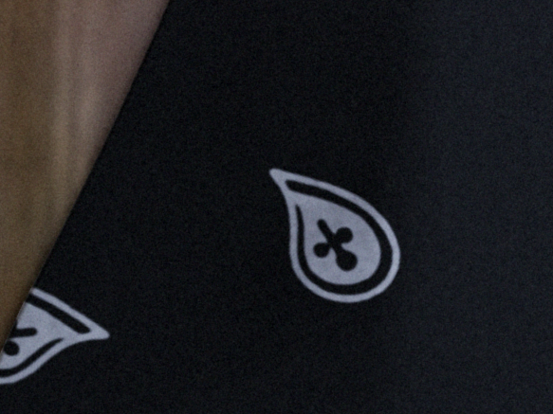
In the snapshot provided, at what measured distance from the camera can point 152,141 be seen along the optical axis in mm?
143

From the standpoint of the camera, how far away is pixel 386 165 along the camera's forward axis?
0.482ft

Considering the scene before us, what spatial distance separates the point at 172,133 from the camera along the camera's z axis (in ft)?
0.470

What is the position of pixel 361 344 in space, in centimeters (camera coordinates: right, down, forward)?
(1.2, 2.0, 14.8)

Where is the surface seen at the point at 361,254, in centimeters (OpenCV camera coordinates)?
(1.2, 0.7, 14.7)

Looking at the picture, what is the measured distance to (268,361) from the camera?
0.147 metres

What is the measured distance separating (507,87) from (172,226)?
0.170ft

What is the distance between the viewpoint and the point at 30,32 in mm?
143

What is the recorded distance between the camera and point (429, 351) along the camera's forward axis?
149 mm

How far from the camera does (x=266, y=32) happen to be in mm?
144

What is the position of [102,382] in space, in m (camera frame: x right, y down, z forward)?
(-0.025, 0.025, 0.145)

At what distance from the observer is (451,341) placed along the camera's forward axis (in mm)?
149

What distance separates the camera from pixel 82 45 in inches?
5.67

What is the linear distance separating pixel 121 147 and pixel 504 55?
0.183 ft
